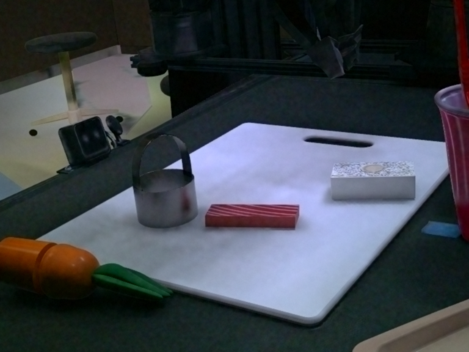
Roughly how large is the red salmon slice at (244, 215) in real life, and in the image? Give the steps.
Actual size ≈ 7.9 cm
Edges: (205, 215), (298, 216)
Size in the image = √((298 - 205)² + (216 - 215)²) = 93 px
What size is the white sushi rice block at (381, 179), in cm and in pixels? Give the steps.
Actual size ≈ 7.3 cm
Edges: (330, 181), (415, 179)
Size in the image = √((415 - 330)² + (181 - 179)²) = 85 px
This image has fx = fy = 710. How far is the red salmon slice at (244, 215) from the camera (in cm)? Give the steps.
Distance from the camera = focal length × actual size / size in the image = 710 × 7.9 / 93 = 60.3 cm
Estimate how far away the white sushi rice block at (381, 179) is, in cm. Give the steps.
Distance from the camera = focal length × actual size / size in the image = 710 × 7.3 / 85 = 61.0 cm
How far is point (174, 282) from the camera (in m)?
0.52
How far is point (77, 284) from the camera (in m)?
0.50
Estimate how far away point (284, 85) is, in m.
1.06
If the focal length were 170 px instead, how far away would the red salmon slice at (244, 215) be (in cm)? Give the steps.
Distance from the camera = focal length × actual size / size in the image = 170 × 7.9 / 93 = 14.4 cm
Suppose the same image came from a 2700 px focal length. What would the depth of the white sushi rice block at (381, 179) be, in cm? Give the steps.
Distance from the camera = focal length × actual size / size in the image = 2700 × 7.3 / 85 = 231.9 cm
